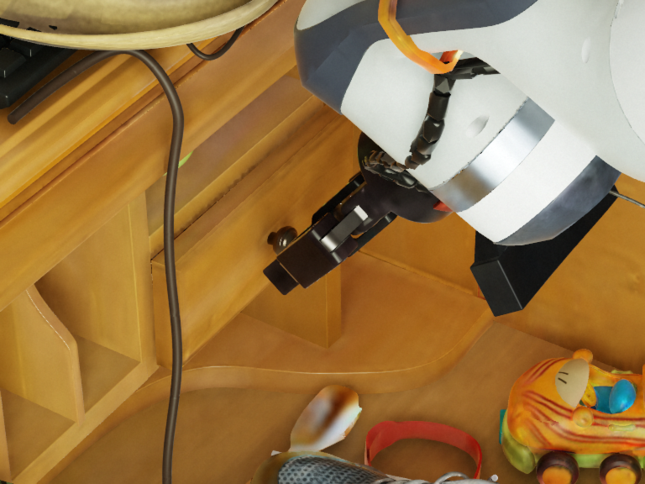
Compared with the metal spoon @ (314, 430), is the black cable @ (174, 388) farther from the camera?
no
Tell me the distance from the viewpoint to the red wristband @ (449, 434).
5.2 ft
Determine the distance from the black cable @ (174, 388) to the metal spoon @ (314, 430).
1.1 ft
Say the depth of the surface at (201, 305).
4.7 ft
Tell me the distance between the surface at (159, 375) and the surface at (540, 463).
0.9 ft
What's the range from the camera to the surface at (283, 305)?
5.4 ft
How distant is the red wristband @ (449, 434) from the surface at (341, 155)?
0.7 ft
